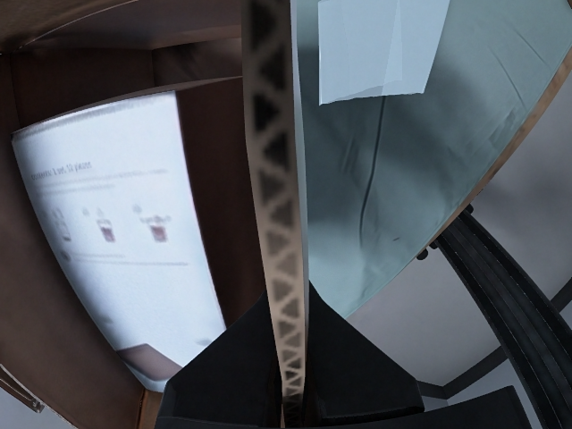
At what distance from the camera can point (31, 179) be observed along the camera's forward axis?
0.071m

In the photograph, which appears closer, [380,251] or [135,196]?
[135,196]

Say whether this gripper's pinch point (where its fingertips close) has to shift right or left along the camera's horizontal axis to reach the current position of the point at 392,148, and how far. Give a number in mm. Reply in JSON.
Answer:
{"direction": "right", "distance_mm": 117}

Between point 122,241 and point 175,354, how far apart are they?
0.217 ft

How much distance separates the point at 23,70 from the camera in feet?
0.211

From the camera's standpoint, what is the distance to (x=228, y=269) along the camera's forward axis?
0.383 feet

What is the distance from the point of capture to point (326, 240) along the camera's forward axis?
1.138 ft

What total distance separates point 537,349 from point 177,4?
0.484 meters

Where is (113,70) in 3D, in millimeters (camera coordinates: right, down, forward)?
(-100, -84, 126)

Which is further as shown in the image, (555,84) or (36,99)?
(555,84)

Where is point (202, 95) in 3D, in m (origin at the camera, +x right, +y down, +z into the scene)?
(-0.027, -0.039, 0.084)

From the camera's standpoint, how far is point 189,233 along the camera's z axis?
8.3cm

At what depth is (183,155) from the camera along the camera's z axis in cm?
7.1

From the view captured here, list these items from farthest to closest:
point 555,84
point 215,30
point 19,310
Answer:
point 555,84
point 215,30
point 19,310

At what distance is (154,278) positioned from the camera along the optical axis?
3.59 inches

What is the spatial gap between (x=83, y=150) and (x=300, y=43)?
9.37 inches

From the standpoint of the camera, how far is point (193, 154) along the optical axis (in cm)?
7.7

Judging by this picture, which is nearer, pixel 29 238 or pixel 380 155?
pixel 29 238

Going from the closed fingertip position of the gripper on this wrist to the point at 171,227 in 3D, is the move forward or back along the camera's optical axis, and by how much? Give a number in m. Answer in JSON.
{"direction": "back", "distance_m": 0.036}

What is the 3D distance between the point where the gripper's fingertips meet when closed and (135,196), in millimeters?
70

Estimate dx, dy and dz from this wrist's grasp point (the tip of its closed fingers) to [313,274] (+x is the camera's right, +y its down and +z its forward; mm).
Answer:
(36, 56, 258)

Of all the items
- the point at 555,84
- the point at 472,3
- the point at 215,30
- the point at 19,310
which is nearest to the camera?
the point at 19,310

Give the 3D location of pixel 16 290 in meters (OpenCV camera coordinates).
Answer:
(-0.100, 0.028, 0.067)

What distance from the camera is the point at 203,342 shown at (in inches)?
4.34

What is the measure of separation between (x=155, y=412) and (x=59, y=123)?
180mm
